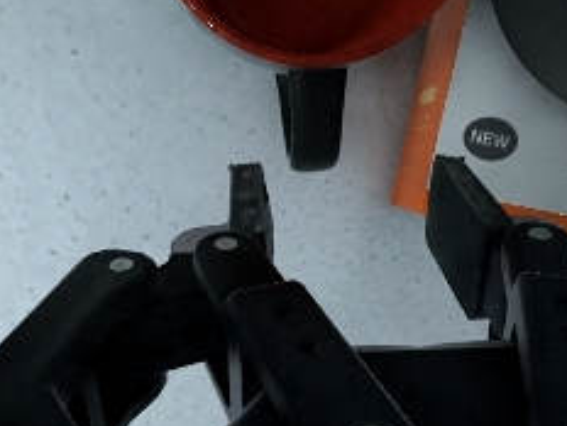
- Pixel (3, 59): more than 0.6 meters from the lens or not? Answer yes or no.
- no
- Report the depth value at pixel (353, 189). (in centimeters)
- 27.4 centimeters
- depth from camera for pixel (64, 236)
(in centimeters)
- 26.7 centimeters
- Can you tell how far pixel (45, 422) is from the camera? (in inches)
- 3.2 inches
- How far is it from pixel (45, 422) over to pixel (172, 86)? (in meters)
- 0.199 meters
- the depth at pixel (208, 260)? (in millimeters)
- 117 millimeters
